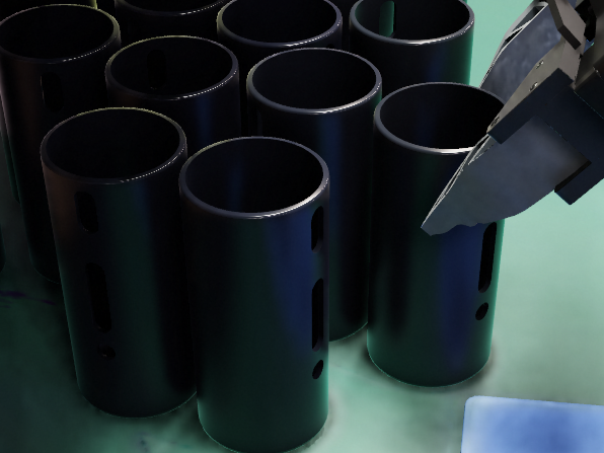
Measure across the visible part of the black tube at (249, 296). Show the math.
True size ≈ 5.1 cm
Opposite edges: (188, 296), (329, 296)
Apparent size = 329 − 188 = 141 px
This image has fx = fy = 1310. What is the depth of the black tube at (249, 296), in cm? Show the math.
Depth = focal length × true size ÷ apparent size = 1310 × 5.1 ÷ 141 = 47.4 cm
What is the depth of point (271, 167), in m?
0.48
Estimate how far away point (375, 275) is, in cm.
51.6
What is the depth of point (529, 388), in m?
0.54
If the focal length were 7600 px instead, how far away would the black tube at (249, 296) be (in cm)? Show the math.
Depth = focal length × true size ÷ apparent size = 7600 × 5.1 ÷ 141 = 274.9 cm
